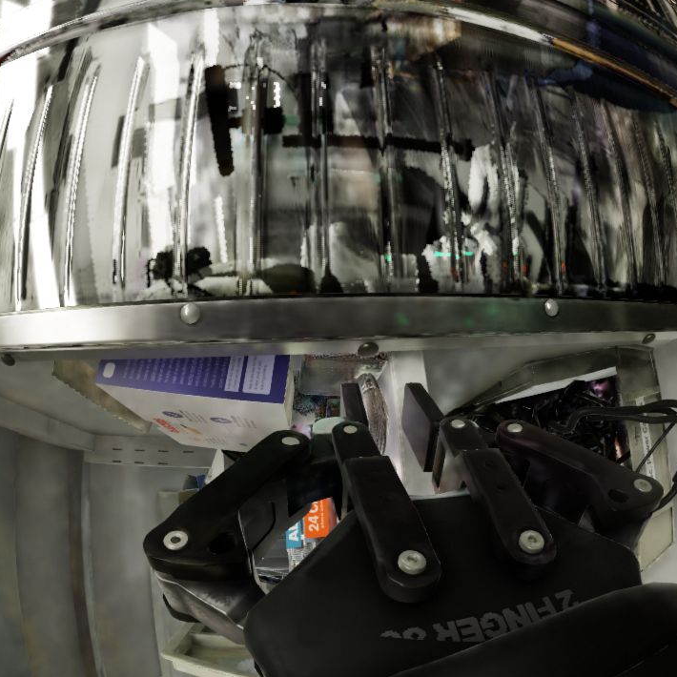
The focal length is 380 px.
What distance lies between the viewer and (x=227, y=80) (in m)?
0.14

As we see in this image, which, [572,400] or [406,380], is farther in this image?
[572,400]

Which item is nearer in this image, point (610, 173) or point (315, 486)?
point (315, 486)

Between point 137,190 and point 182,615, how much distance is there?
0.15 m

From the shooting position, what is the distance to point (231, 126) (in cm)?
13.8

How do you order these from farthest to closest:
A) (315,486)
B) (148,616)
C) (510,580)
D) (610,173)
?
(148,616), (610,173), (315,486), (510,580)

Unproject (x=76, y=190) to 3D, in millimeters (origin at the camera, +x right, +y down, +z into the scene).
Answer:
(-116, -66, 131)

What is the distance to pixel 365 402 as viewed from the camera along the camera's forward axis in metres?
0.18

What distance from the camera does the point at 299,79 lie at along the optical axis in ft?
0.46

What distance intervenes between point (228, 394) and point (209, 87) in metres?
0.14

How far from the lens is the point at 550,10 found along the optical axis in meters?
0.14

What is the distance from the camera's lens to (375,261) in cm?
14.7

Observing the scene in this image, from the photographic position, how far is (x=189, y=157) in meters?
0.14

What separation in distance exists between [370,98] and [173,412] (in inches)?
7.40

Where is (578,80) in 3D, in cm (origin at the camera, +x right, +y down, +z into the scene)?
(14.0, -15.1, 15.4)

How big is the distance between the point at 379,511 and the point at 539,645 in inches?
1.93

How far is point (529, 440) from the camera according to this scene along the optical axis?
103 mm

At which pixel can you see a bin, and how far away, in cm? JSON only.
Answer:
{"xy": [529, 378], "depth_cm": 28.7}
